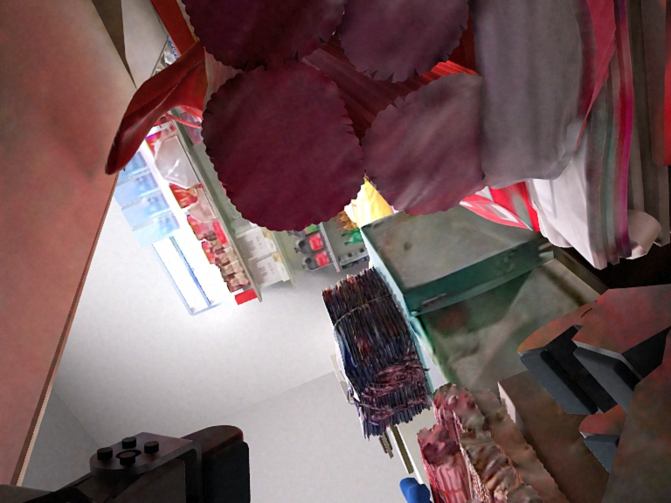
<question>How far off is the point at (664,288) from whoever took this picture?</question>
<answer>The point at (664,288) sits about 0.123 meters away.</answer>
<question>What's the camera depth reading for the point at (663,249)?</question>
<answer>That's 1.127 meters.</answer>
<question>Measure how far the point at (590,207) and the point at (663,249) are from each other.</question>
<answer>I get 1.027 meters.</answer>
<question>closer one? the point at (518,403) / the point at (651,73)</question>
<answer>The point at (651,73) is nearer.</answer>
<question>How far is the point at (356,340) from me, looking through this camera?</question>
<answer>1.267 meters, roughly.</answer>
